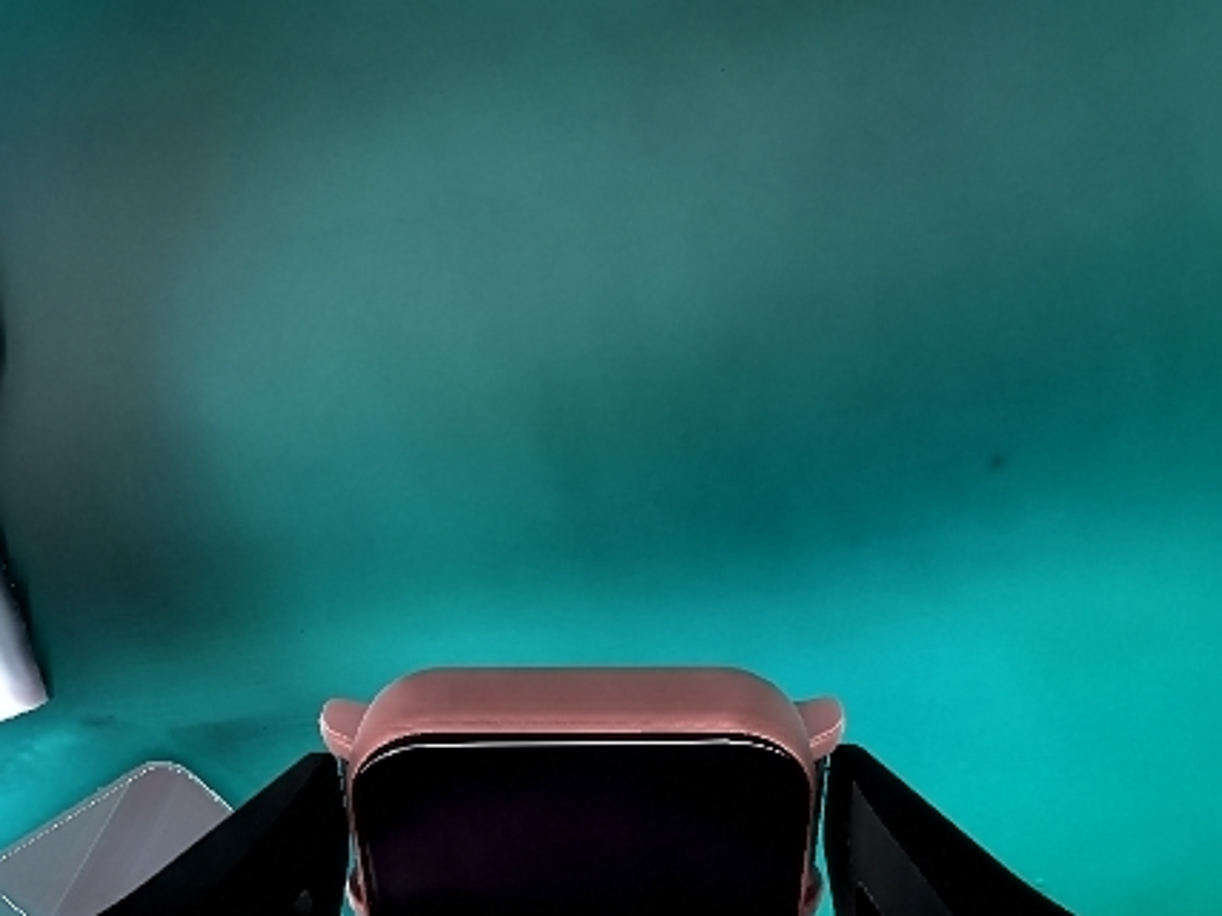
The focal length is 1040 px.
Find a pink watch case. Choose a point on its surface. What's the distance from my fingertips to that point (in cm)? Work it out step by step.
Where the fingertips would meet: pixel (583, 790), depth ≈ 11.7 cm
Pink watch case: pixel (496, 785), depth ≈ 10.0 cm
Ahead = object depth - fingertip depth = 10.0 - 11.7 = -1.7 cm
Right of the fingertips ≈ -0.8 cm
Down from the fingertips ≈ -0.5 cm
Straight-line distance = √(ahead² + right² + down²) = √((-1.7)² + (-0.8)² + (-0.5)²) = 1.9 cm
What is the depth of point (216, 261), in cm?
15.5
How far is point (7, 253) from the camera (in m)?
0.155
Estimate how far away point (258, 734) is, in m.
0.197
